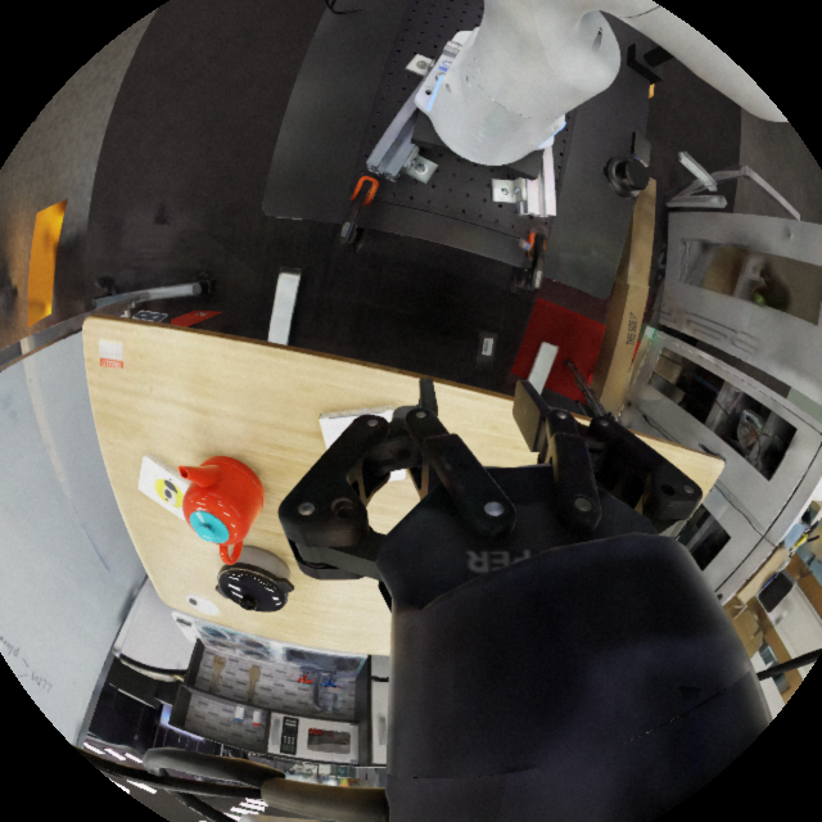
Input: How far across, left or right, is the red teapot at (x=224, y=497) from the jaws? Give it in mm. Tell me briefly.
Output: Should be 256mm to the left.
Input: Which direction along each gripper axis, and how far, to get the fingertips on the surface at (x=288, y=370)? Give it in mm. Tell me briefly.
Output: You'd move 172mm to the left, 52mm down and 170mm forward.
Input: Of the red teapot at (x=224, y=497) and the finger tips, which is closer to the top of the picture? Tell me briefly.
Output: The finger tips are closer to the top edge than the red teapot at (x=224, y=497).
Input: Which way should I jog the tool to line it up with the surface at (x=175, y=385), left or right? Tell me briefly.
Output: Going by the photo, left.
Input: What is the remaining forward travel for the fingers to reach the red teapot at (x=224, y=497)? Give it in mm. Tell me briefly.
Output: Close to 89mm.
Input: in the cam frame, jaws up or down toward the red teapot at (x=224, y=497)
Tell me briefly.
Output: Needs to go down.
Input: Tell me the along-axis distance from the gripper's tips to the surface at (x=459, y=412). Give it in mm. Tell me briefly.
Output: That'd be 180mm.
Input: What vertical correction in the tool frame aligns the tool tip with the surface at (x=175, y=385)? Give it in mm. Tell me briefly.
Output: It's 61mm down in the gripper's frame.
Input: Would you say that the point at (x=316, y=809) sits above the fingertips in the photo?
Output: No.
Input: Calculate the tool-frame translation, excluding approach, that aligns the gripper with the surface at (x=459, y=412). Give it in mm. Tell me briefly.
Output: You'd move 23mm to the right and 111mm down.
